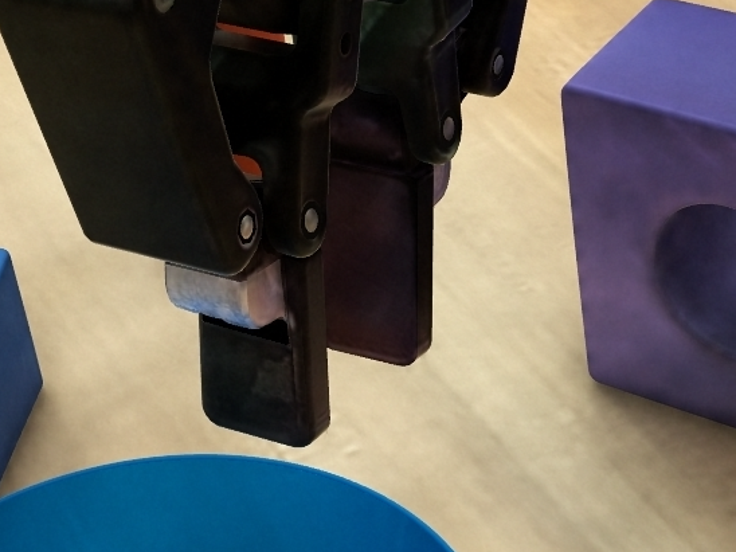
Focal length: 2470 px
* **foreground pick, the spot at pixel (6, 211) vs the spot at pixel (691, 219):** the spot at pixel (691, 219)
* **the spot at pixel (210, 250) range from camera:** 15 in
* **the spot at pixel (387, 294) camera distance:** 17 in
